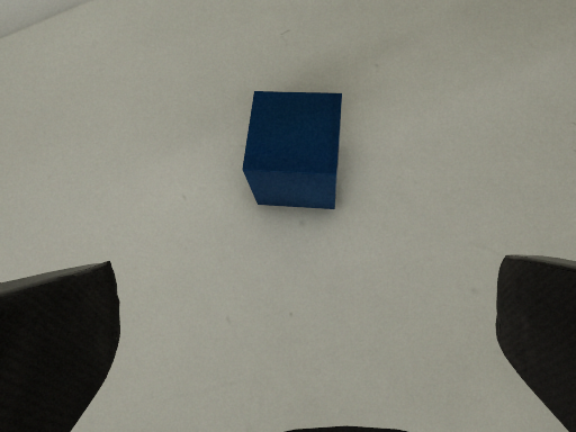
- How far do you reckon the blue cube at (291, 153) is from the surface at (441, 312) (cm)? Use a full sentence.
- The distance from the blue cube at (291, 153) to the surface at (441, 312) is 12.2 centimeters.
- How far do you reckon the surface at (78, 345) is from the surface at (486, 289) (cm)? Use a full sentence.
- The distance from the surface at (78, 345) to the surface at (486, 289) is 21.6 centimeters.
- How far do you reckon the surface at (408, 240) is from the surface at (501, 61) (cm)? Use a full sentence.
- The distance from the surface at (408, 240) to the surface at (501, 61) is 14.7 centimeters.
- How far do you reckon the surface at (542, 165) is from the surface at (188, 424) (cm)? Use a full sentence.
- The distance from the surface at (542, 165) to the surface at (188, 424) is 25.9 centimeters.
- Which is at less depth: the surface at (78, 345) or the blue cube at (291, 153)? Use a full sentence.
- Weighing the surface at (78, 345) against the blue cube at (291, 153) for camera distance, the nearer is the surface at (78, 345).
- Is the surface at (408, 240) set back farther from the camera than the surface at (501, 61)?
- no
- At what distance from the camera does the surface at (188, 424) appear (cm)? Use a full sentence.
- In this image, the depth of the surface at (188, 424) is roughly 22.1 centimeters.
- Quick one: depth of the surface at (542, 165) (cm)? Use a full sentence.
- The estimated depth of the surface at (542, 165) from the camera is 25.2 centimeters.
